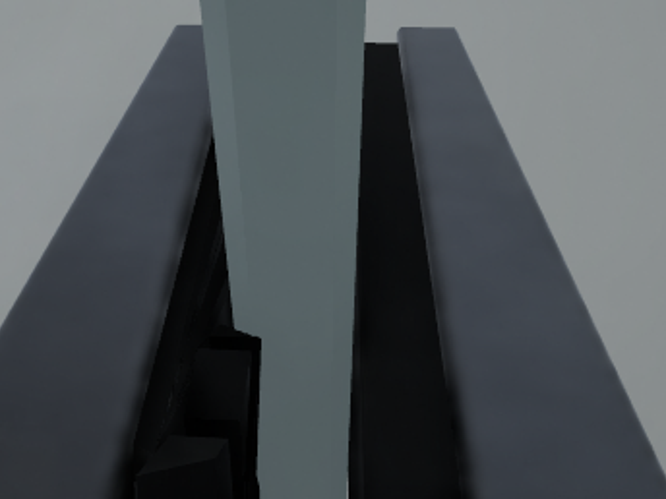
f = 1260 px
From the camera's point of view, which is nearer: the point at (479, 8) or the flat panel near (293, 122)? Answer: The flat panel near (293, 122)
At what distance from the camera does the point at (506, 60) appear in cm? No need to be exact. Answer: 31 centimetres
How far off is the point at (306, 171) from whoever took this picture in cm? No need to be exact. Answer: 4 centimetres
